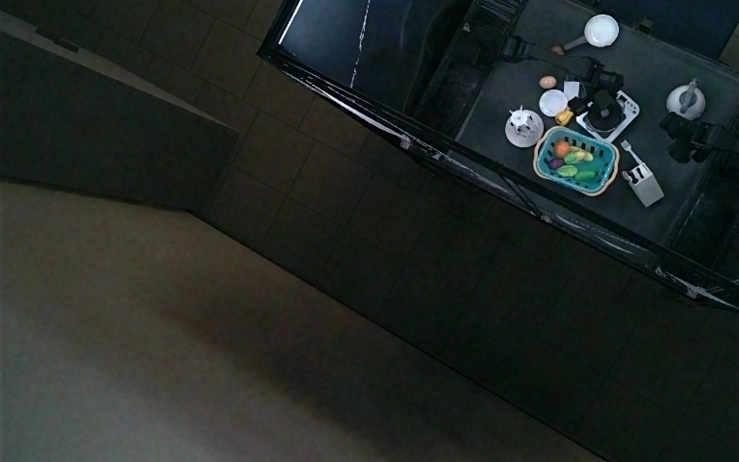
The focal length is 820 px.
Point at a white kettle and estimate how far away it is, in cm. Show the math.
Position in the image: (686, 110)
Opposite edges: (678, 87), (696, 118)
Apparent size = √((696 - 678)² + (118 - 87)²) = 36 px
Real size ≈ 12.3 cm
Distance from the camera = focal length · real size / apparent size = 820 · 12.3 / 36 = 280.2 cm
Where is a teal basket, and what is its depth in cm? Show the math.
Position in the image: (595, 164)
Opposite edges: (537, 145), (615, 175)
Apparent size = √((615 - 537)² + (175 - 145)²) = 84 px
Real size ≈ 28.6 cm
Distance from the camera = focal length · real size / apparent size = 820 · 28.6 / 84 = 279.2 cm
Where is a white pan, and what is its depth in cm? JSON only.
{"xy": [603, 29], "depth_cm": 294.2}
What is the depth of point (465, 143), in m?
3.057
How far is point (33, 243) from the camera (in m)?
2.308
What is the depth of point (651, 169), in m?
2.868
